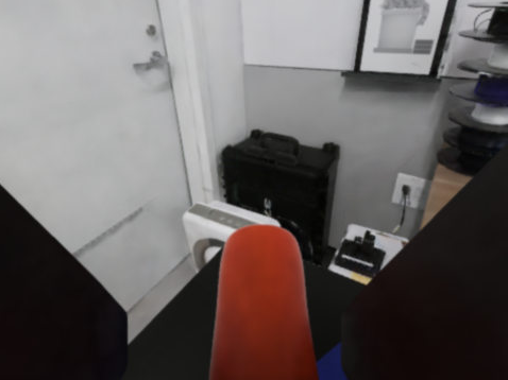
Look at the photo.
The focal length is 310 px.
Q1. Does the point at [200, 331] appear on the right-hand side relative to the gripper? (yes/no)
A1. no

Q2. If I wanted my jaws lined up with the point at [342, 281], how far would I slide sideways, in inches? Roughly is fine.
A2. My estimate is 4 in to the right.

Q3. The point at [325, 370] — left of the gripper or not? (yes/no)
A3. no

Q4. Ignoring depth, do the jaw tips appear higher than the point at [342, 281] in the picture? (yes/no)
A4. No.

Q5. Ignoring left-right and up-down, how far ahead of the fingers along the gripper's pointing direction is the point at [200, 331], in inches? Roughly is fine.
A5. Approx. 7 in.

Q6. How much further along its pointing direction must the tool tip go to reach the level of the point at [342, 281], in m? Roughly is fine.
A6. Roughly 0.20 m.

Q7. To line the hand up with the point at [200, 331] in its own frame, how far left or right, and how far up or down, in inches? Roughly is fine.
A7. It's 1 in to the left and 4 in down in the gripper's frame.

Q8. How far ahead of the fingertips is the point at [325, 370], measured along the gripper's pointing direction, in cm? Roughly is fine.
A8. That'd be 6 cm.

